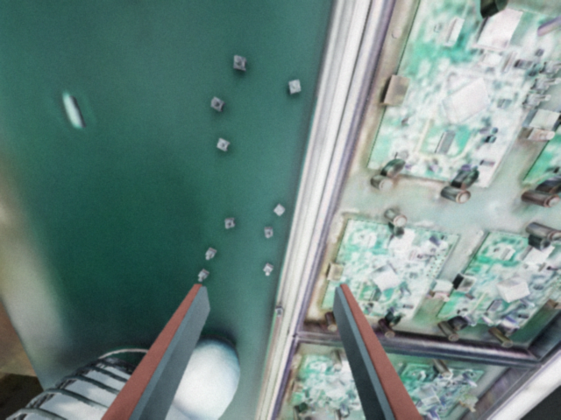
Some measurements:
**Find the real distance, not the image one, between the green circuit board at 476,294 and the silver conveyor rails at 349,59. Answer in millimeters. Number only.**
237

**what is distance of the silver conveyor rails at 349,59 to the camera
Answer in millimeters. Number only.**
109

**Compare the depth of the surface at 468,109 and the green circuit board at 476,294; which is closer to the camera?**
surface at 468,109

